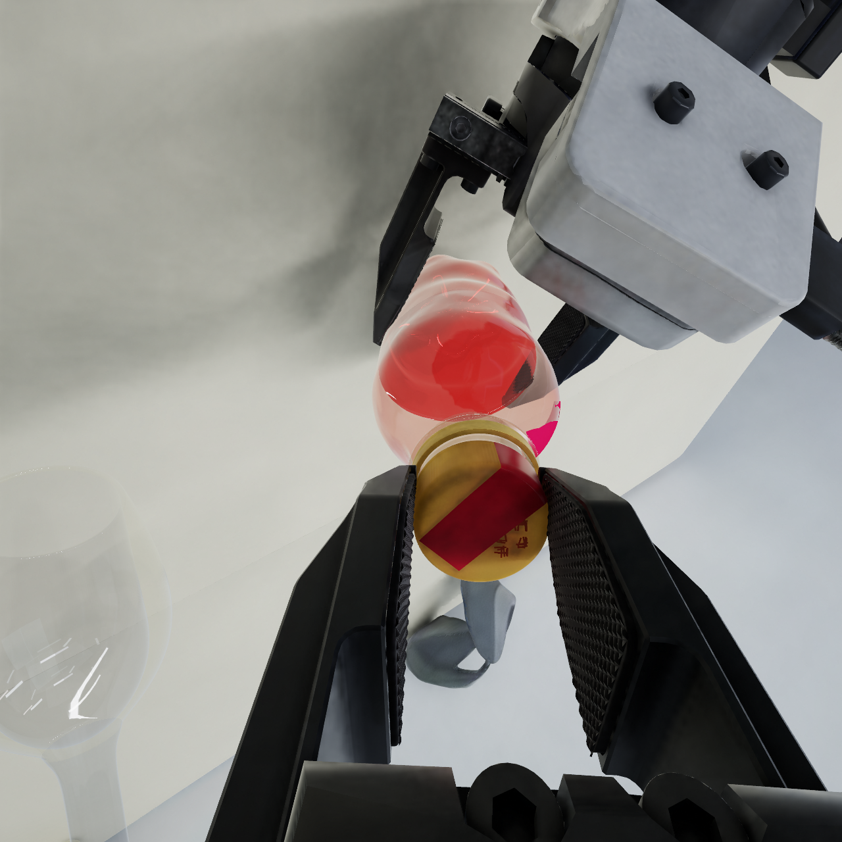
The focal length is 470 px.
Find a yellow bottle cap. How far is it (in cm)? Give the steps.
Pixel: (496, 498)
Opposite edges: (477, 582), (485, 440)
Span in pixels = √((485 − 477)² + (582 − 440)²) = 142 px
Actual span ≈ 3.1 cm
Depth = focal length × actual span ÷ span in pixels = 470 × 3.1 ÷ 142 = 10.3 cm
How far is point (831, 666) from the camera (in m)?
0.681
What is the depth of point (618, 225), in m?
0.071
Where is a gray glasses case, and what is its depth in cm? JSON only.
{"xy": [426, 658], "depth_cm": 59.7}
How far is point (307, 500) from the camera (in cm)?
30.4
